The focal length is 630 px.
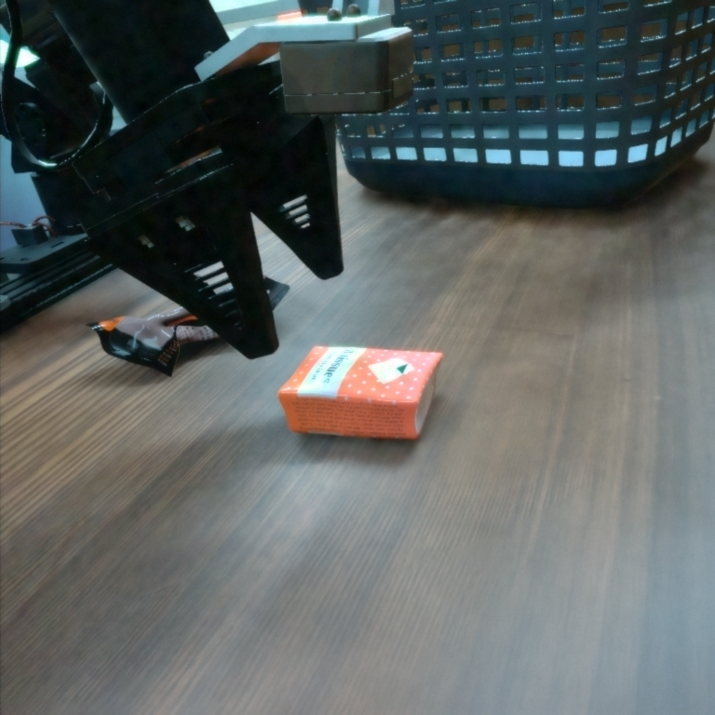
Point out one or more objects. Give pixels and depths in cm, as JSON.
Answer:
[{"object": "blue grey plastic basket", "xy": [422, 149], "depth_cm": 62.4}]

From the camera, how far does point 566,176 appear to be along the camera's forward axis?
538mm

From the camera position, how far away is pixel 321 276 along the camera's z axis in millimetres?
347

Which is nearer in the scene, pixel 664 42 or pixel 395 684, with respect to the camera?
pixel 395 684

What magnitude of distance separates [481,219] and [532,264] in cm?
12.6

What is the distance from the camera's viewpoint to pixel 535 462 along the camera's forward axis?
291 millimetres

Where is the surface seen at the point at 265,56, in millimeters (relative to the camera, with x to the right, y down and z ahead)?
(-39, -128, 266)

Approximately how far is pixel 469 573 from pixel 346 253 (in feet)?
1.240

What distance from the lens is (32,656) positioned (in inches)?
9.49

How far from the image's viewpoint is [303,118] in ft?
0.935

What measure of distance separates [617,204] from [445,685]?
466 mm

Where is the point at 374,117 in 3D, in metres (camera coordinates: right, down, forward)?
(0.018, -0.246, 0.643)

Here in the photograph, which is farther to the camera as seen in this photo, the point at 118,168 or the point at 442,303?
the point at 442,303

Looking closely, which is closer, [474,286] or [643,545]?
[643,545]

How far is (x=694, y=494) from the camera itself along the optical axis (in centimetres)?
25.9

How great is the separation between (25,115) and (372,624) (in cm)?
52.6

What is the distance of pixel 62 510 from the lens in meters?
0.315

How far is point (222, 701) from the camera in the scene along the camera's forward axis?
0.698 ft
